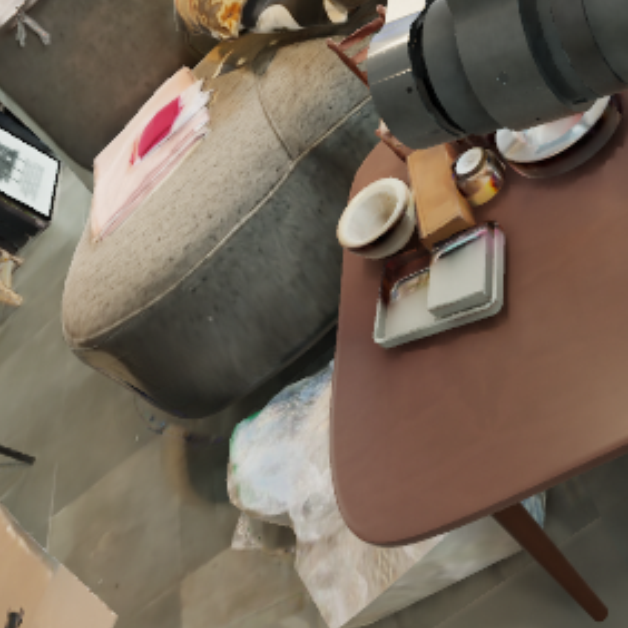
Does a 5.3 centimeters opening suffice to grasp the cream bowl seen at x=368, y=217 across its width?
Answer: no
In this picture, how far from the camera is the orange floral cushion seen at x=234, y=7?
Answer: 159 centimeters
Please report the distance between the lens and the cream bowl seen at x=368, y=217.
Answer: 122 centimeters
